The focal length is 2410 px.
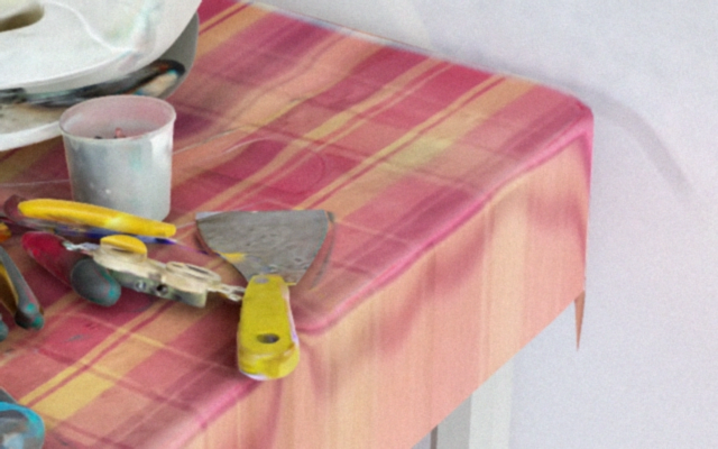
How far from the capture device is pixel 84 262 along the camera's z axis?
4.478 feet

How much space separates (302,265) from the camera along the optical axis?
4.604ft

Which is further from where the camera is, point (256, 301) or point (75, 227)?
point (75, 227)

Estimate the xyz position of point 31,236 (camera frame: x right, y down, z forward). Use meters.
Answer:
(-0.190, 0.007, 1.404)

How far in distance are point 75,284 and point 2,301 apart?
4.4cm

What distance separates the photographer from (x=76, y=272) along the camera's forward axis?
4.456ft

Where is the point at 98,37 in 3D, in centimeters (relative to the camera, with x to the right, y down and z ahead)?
(-16.0, -11.4, 147.7)

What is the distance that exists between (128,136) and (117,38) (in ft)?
0.198

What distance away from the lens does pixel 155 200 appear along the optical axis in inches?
56.59

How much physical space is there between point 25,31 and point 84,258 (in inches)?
6.74

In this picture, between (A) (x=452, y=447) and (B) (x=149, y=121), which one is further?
(A) (x=452, y=447)

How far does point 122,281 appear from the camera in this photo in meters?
1.364

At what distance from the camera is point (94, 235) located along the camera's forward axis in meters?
1.431

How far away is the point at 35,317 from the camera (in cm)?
132.1

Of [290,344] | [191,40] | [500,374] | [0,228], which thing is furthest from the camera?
[500,374]

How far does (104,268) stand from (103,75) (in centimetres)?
16.6

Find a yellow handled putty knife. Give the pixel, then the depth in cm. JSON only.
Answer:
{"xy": [282, 254], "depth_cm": 141.6}

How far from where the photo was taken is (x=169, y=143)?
1436 mm
